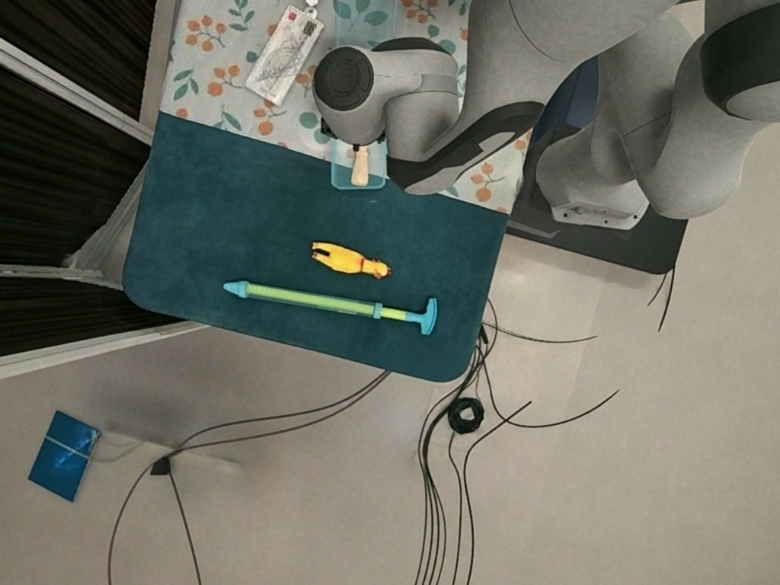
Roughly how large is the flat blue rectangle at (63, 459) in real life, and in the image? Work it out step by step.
Actual size ≈ 26.3 cm
Opposite edges: (50, 491), (80, 421)
Apparent size = √((80 - 50)² + (491 - 421)²) = 76 px
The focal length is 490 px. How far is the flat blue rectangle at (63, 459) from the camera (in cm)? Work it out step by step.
Depth = focal length · actual size / apparent size = 490 · 26.3 / 76 = 169.6 cm
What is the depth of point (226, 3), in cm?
95.1
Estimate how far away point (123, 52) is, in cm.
130.5
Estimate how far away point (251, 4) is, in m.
0.951
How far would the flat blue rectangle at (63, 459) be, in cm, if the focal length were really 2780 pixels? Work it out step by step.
Depth = focal length · actual size / apparent size = 2780 · 26.3 / 76 = 962.0 cm
